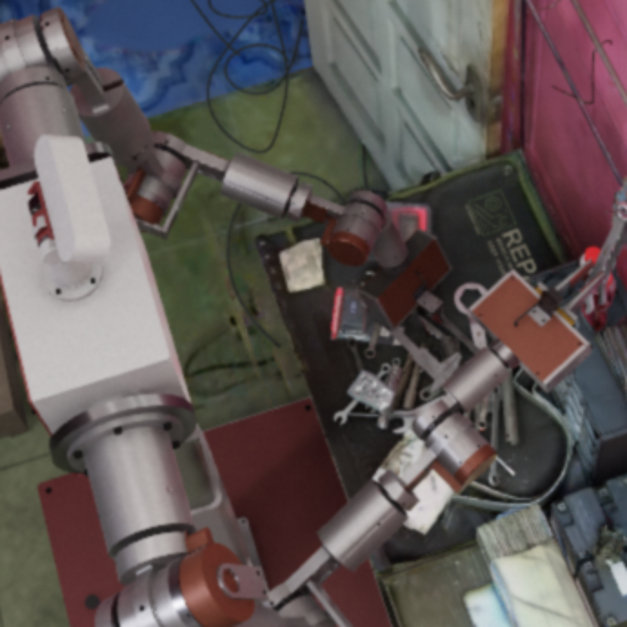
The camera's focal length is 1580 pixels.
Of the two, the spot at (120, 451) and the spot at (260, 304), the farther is the spot at (260, 304).
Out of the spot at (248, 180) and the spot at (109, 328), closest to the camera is the spot at (109, 328).
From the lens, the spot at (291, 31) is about 393 centimeters away.
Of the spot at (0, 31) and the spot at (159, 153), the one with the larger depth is the spot at (159, 153).
